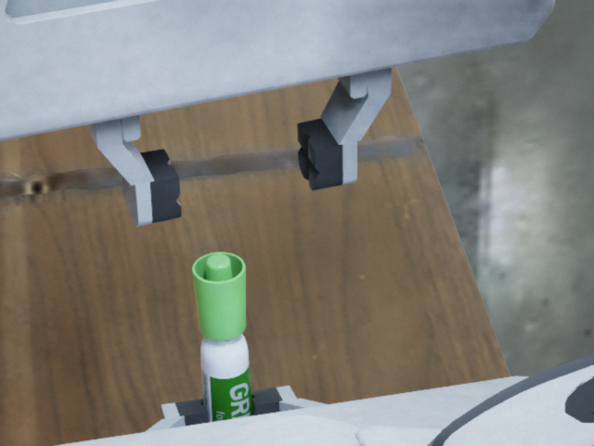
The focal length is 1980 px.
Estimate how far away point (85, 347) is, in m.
0.919
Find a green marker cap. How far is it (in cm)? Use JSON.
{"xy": [214, 289], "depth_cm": 63.4}
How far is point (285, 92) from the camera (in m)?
1.101
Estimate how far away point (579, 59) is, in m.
1.310
